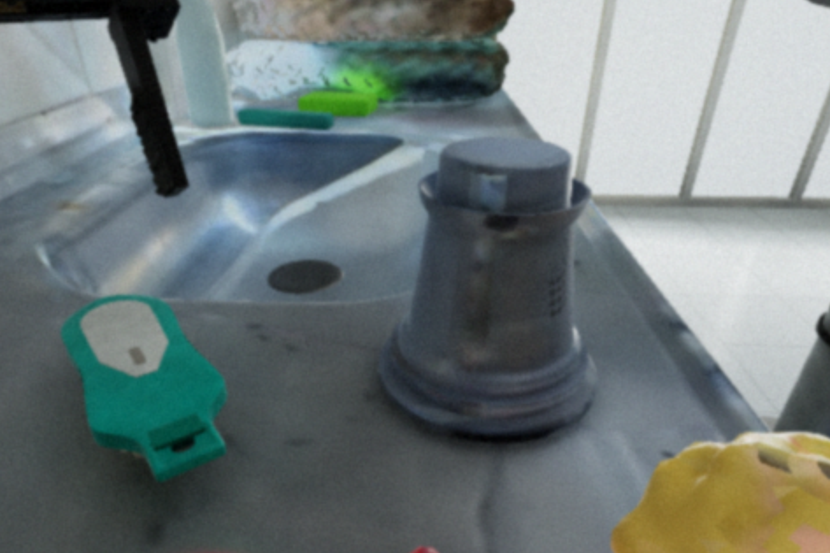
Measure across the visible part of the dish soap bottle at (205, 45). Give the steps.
True size ≈ 6.1 cm
Edge pixels: (177, 50), (224, 42)
Apparent size = √((224 - 177)² + (50 - 42)²) = 48 px
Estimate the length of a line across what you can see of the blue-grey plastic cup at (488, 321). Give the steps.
True size ≈ 12.3 cm
Edge pixels: (488, 137), (488, 442)
Apparent size = 442 - 137 = 305 px
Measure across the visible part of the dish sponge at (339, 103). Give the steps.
True size ≈ 11.9 cm
Edge pixels: (298, 102), (377, 105)
Apparent size = √((377 - 298)² + (105 - 102)²) = 79 px
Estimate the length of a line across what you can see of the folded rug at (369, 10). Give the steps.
True size ≈ 47.2 cm
Edge pixels: (237, 12), (513, 8)
Apparent size = √((513 - 237)² + (12 - 8)²) = 276 px
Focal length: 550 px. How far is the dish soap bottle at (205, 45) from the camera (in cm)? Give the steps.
Distance = focal length × true size / apparent size = 550 × 6.1 / 48 = 69.9 cm
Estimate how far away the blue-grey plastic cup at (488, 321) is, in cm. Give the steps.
Distance = focal length × true size / apparent size = 550 × 12.3 / 305 = 22.2 cm
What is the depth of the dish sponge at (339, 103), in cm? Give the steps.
Distance = focal length × true size / apparent size = 550 × 11.9 / 79 = 82.8 cm
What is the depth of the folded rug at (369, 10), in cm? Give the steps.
Distance = focal length × true size / apparent size = 550 × 47.2 / 276 = 94.1 cm
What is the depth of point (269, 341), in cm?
29.7
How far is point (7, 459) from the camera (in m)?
0.22
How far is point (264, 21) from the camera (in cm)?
94.2
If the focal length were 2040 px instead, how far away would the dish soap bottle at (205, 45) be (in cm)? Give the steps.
Distance = focal length × true size / apparent size = 2040 × 6.1 / 48 = 259.2 cm
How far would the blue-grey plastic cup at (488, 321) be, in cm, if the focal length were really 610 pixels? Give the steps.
Distance = focal length × true size / apparent size = 610 × 12.3 / 305 = 24.6 cm
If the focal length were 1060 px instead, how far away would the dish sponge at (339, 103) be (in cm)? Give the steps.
Distance = focal length × true size / apparent size = 1060 × 11.9 / 79 = 159.7 cm
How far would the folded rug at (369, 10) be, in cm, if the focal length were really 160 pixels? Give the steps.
Distance = focal length × true size / apparent size = 160 × 47.2 / 276 = 27.4 cm
